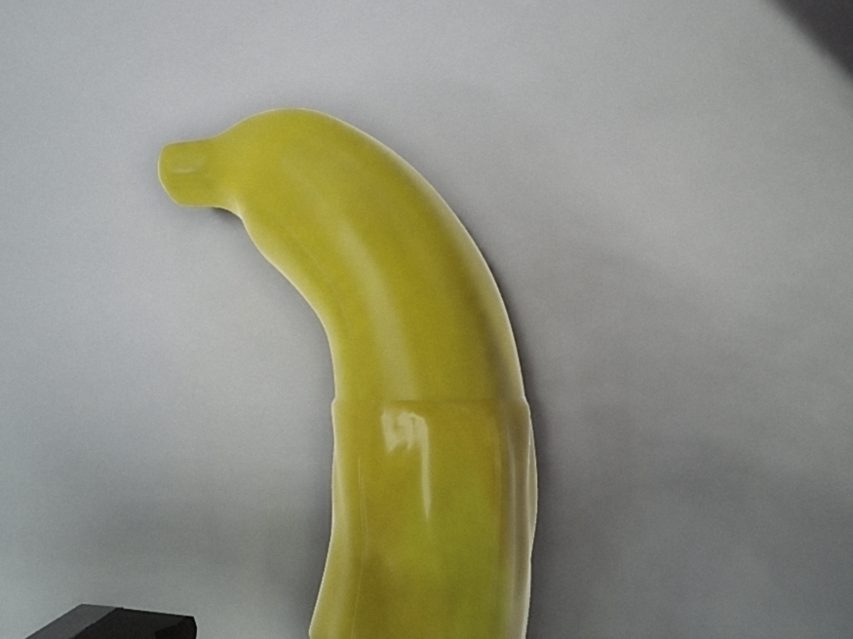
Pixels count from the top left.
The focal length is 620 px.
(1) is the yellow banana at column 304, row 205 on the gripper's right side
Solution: Nope
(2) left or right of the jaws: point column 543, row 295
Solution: Right
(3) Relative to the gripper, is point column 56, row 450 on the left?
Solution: Yep
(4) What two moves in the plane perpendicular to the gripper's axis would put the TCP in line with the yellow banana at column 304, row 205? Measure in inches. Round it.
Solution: 1 in left, 3 in up
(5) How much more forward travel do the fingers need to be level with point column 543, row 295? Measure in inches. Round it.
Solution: ~2 in
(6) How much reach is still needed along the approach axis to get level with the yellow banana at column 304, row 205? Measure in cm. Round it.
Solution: ~1 cm
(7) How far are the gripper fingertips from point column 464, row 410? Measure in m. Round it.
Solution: ~0.04 m
